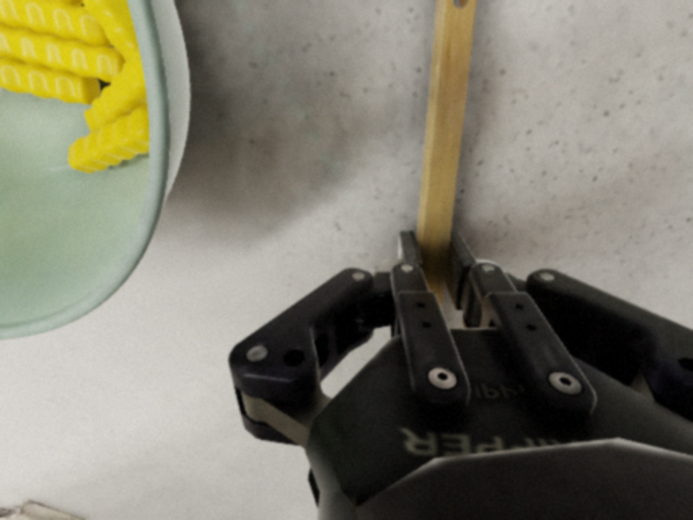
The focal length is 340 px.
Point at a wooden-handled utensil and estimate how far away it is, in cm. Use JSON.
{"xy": [445, 165], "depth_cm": 13.7}
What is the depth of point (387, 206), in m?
0.17
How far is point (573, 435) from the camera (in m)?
0.07
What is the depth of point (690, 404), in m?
0.08
